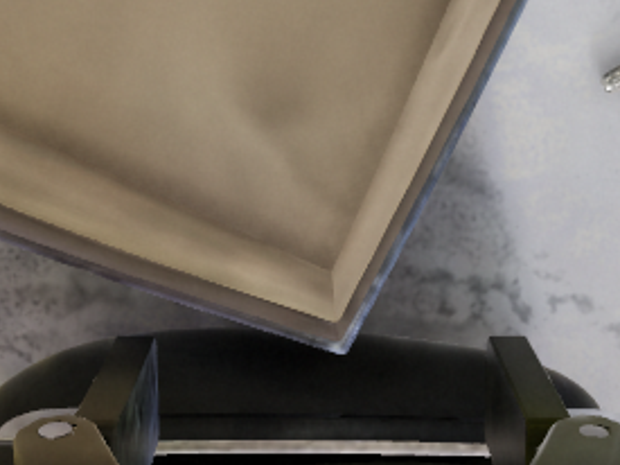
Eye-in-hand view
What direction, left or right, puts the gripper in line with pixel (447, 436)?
Right
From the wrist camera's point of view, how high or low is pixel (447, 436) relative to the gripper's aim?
Down by 1 inch
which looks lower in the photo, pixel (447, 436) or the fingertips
Pixel (447, 436)
